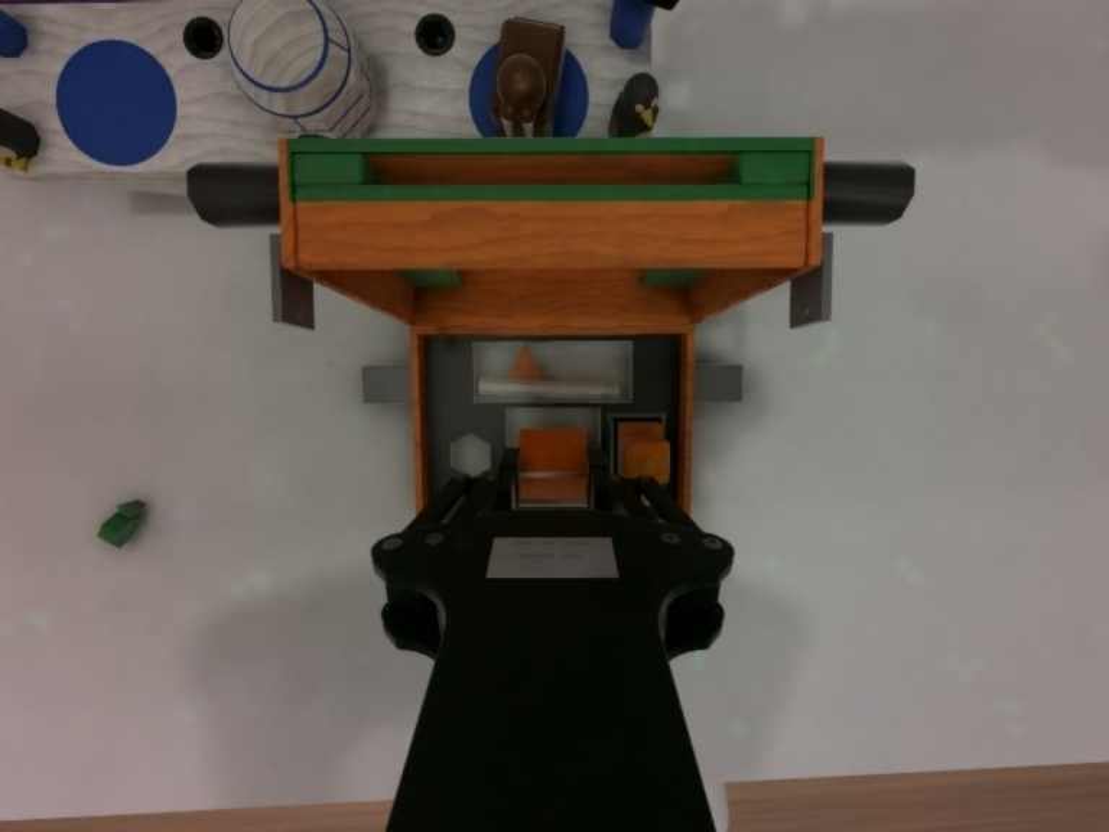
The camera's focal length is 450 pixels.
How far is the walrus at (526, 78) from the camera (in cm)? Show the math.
True size ~ 2.1 cm
Endpoints: (495, 74), (560, 84)
Size in pixels = sqrt((560 - 495)**2 + (84 - 74)**2) = 66 px
Depth = focal length * true size / size in pixels = 450 * 2.1 / 66 = 14.3 cm
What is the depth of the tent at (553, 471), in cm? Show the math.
True size ~ 2.9 cm
Endpoints: (553, 429), (553, 499)
Size in pixels = 499 - 429 = 70 px
Depth = focal length * true size / size in pixels = 450 * 2.9 / 70 = 18.6 cm
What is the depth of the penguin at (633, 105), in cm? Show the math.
True size ~ 1.4 cm
Endpoints: (616, 100), (658, 114)
Size in pixels = sqrt((658 - 616)**2 + (114 - 100)**2) = 44 px
Depth = focal length * true size / size in pixels = 450 * 1.4 / 44 = 14.3 cm
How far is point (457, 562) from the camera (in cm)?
10.7
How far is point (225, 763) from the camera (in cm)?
22.5
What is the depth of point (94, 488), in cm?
21.3
